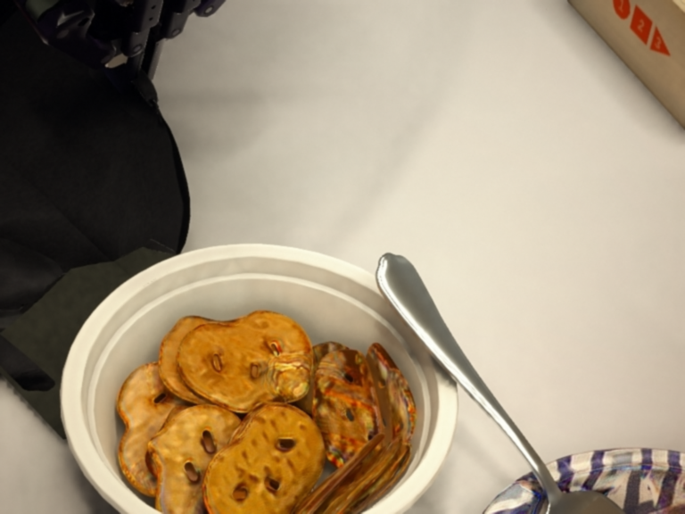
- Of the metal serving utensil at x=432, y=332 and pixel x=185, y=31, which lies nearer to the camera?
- The metal serving utensil at x=432, y=332
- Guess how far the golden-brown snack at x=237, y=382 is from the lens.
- 25.6 inches
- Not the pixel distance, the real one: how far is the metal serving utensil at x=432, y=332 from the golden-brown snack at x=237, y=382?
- 3.3 inches
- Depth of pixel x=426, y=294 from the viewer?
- 24.9 inches
